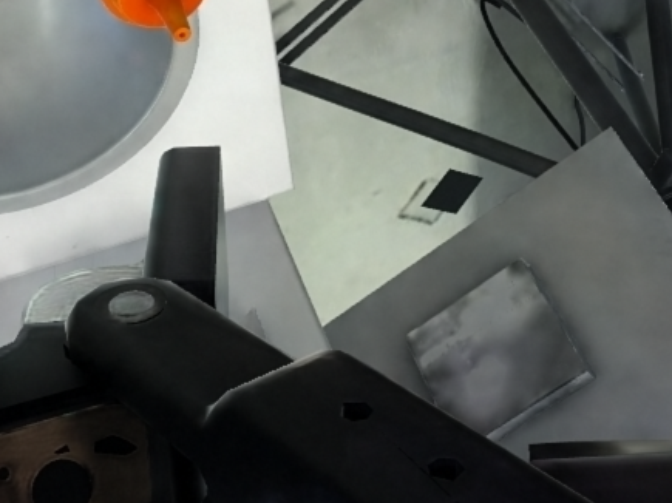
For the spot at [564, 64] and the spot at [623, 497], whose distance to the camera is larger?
the spot at [564, 64]
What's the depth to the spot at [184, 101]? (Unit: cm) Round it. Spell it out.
fifty-two centimetres
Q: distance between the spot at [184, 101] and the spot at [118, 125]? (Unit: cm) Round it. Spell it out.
three centimetres
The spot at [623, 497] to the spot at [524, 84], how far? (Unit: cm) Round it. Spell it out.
eighty-seven centimetres
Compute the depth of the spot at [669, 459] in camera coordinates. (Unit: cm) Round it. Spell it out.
ten centimetres
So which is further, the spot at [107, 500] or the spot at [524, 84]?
the spot at [524, 84]
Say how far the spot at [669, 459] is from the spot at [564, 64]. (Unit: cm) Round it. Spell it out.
eighty-four centimetres
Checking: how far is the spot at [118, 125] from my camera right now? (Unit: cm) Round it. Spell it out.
fifty-three centimetres
